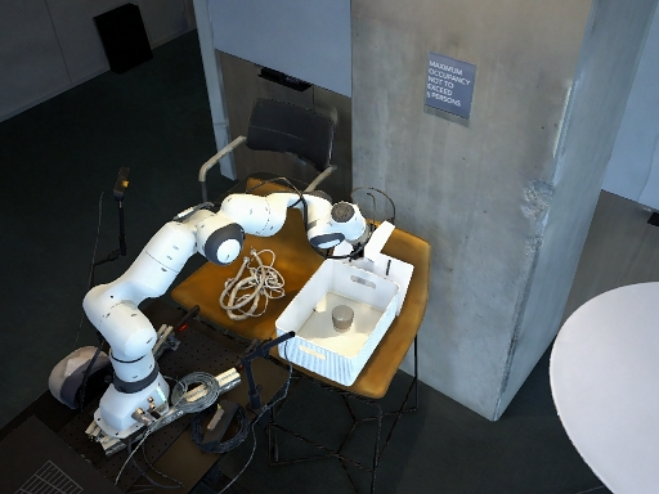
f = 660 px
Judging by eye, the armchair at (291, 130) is 3.3 m from the camera.
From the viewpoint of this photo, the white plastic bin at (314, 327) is 2.3 m away.
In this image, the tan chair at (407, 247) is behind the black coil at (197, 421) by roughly 0.4 m.
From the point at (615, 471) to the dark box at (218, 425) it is 1.0 m.
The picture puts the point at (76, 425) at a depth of 1.9 m.
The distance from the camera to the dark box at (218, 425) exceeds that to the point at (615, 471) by 0.3 m.
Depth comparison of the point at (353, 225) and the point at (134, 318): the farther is the point at (353, 225).
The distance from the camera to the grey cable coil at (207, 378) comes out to 2.0 m.
